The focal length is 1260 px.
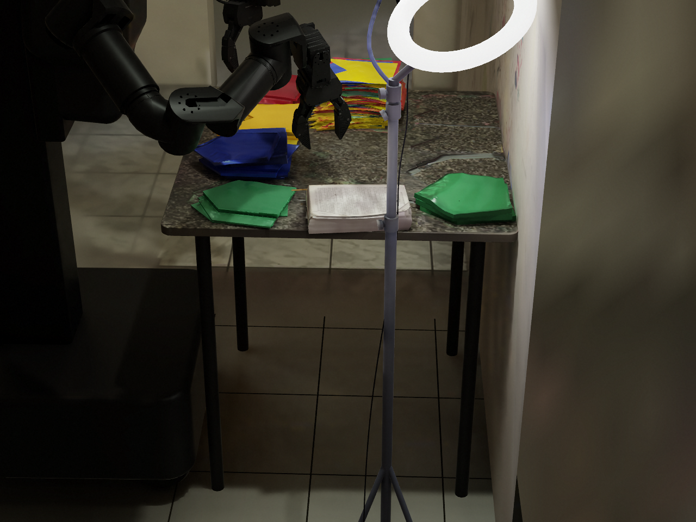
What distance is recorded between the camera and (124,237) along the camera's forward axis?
13.235 feet

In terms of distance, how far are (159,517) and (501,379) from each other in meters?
0.852

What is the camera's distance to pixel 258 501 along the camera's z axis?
2.964 m

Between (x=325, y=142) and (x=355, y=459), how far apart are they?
78.7 centimetres

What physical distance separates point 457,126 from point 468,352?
56.2 cm

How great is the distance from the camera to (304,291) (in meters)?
3.764

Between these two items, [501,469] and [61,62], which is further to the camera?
[501,469]

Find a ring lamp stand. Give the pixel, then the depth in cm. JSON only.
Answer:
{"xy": [416, 56], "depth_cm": 216.5}

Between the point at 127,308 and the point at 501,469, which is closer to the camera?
the point at 501,469

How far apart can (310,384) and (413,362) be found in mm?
299

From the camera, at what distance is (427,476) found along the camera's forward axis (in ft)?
9.993

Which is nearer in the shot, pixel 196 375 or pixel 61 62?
pixel 61 62

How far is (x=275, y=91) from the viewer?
3044 millimetres

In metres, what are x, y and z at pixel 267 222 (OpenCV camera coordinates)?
(-0.163, -0.079, 2.566)

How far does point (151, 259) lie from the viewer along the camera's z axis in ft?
12.854

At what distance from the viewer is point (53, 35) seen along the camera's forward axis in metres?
2.393

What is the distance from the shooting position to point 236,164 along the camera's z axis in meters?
2.728

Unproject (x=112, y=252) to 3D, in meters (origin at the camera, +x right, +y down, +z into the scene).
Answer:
(-0.740, -0.028, 3.957)
